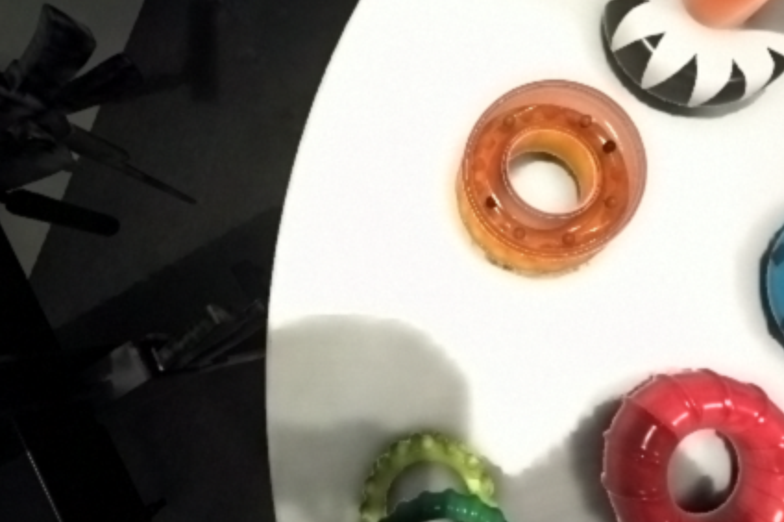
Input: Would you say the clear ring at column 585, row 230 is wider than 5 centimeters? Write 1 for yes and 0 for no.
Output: 1
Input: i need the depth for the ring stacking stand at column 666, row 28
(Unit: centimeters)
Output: roughly 17.4 centimeters
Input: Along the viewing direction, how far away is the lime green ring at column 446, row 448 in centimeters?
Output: roughly 16.7 centimeters
